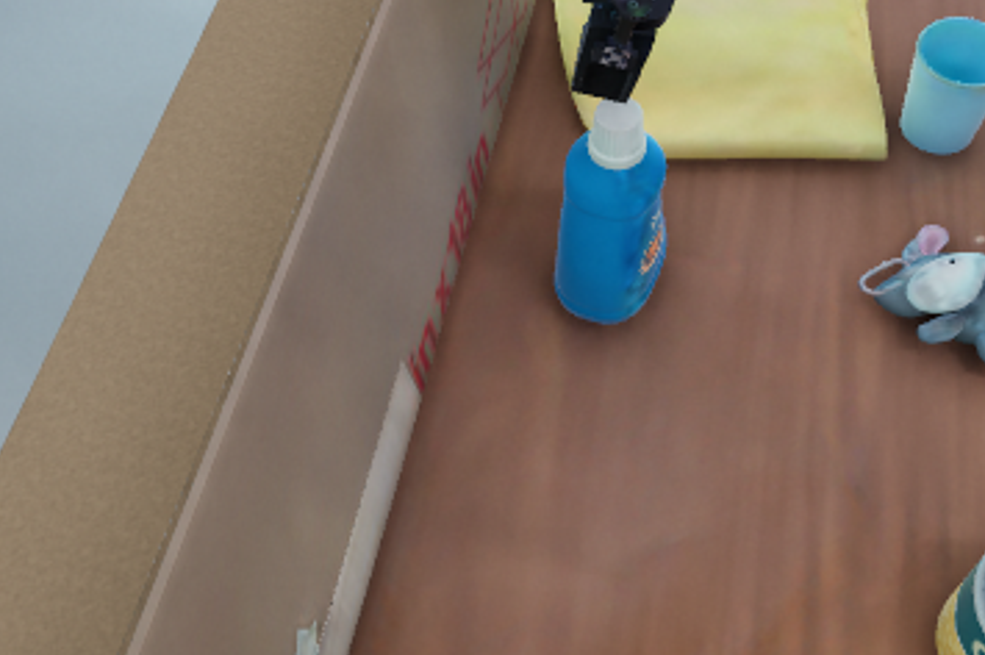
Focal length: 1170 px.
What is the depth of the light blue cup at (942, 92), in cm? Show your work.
True span ≈ 7.3 cm
Opposite edges: (912, 144), (984, 22)
Span in pixels = √((984 - 912)² + (144 - 22)²) = 142 px
Distance from the camera = focal length · true span / span in pixels = 1170 · 7.3 / 142 = 60.1 cm
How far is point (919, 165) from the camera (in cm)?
64.1
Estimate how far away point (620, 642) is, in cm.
49.8
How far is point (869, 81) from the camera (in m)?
0.67
